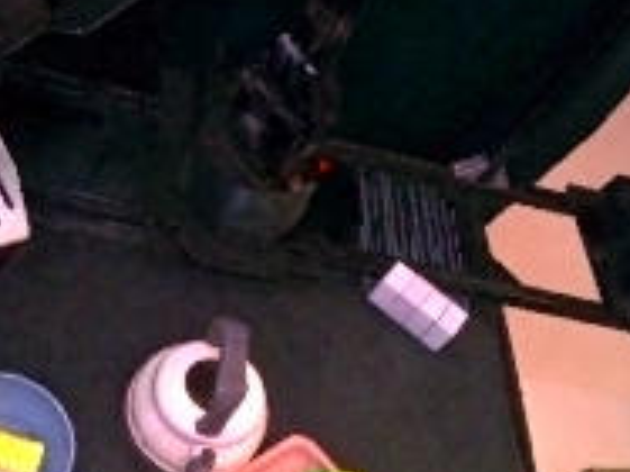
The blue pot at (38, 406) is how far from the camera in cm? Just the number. 51.6
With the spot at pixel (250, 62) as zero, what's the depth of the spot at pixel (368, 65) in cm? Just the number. 21.6
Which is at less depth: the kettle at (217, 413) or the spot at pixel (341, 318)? kettle at (217, 413)
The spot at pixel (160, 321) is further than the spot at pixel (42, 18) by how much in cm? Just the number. 25.8
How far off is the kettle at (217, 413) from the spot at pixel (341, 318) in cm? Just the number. 26.8
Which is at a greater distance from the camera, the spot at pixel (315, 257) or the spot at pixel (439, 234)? spot at pixel (439, 234)
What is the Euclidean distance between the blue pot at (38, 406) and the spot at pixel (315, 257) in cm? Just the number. 33.5
